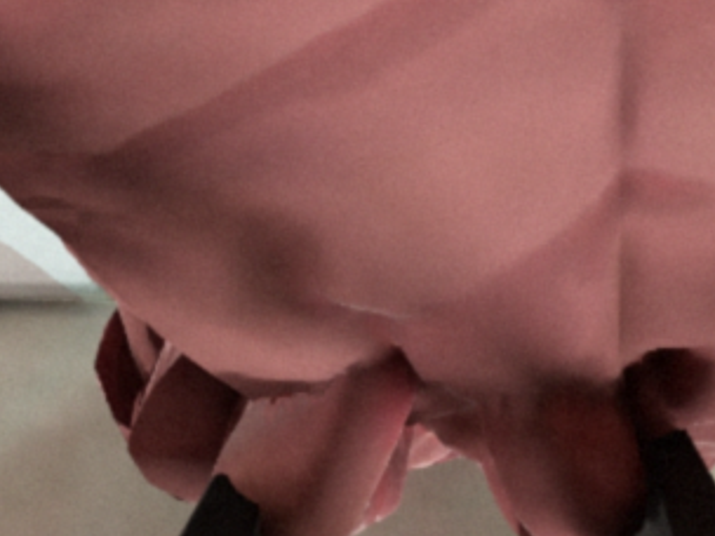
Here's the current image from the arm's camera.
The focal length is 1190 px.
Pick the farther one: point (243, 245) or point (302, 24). point (243, 245)
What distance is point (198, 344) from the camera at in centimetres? 9.8
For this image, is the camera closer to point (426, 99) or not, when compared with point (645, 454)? Yes.
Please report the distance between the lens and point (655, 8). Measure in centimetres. 7.4
